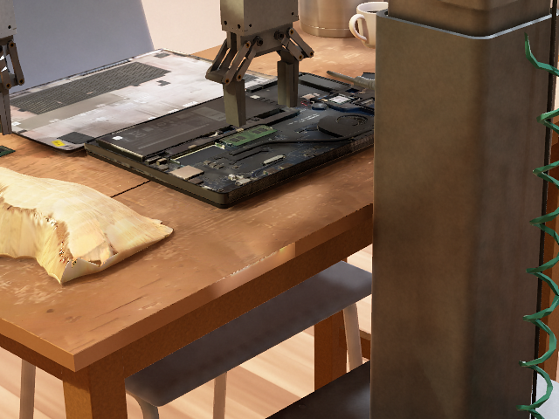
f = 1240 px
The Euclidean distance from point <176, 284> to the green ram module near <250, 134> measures 0.36 m.
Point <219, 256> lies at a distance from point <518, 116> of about 0.33 m.
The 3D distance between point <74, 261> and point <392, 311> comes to 0.35 m.
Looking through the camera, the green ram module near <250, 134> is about 1.53 m away.
